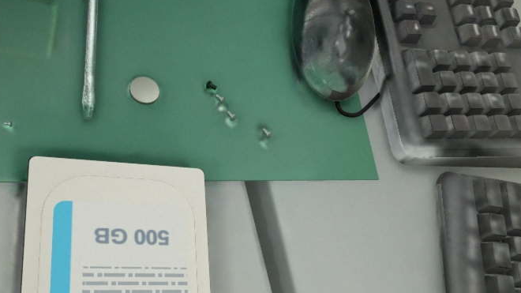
the silver coin battery @ <139, 93> width across - 0.8 inches.
the long green-handled screwdriver @ <88, 80> camera distance - 13.8 inches.
spatial distance the black computer mouse @ <338, 68> to the silver coin battery @ <139, 93> - 5.6 inches.
